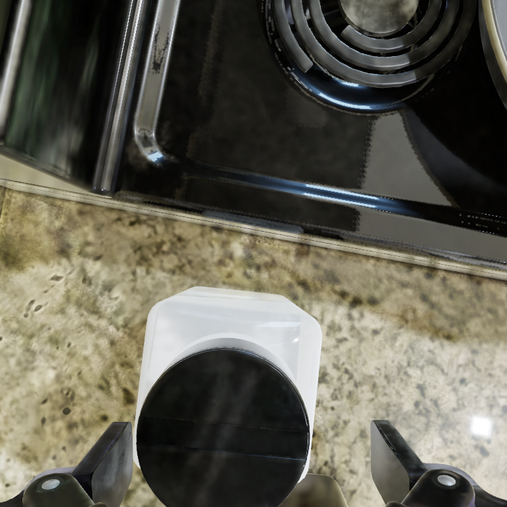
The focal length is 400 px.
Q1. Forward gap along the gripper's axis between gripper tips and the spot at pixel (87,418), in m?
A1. 0.13 meters

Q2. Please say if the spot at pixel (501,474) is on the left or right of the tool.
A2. right

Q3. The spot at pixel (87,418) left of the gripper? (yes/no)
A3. yes

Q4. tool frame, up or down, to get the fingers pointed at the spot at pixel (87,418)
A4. down

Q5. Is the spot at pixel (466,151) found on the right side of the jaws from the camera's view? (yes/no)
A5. yes

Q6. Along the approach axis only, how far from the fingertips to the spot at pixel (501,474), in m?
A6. 0.14 meters

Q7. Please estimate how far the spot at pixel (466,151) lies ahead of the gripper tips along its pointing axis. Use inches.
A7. 4 inches

